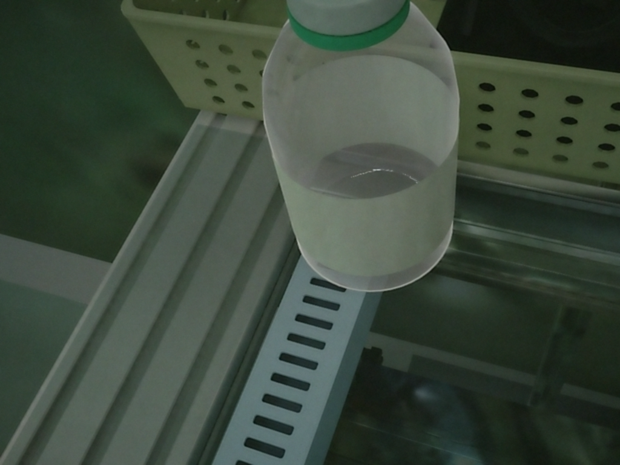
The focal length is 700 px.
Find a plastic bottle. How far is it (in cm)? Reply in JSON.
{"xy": [388, 168], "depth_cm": 26.9}
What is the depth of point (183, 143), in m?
0.43
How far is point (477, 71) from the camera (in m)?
0.33
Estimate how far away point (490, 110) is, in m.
0.38
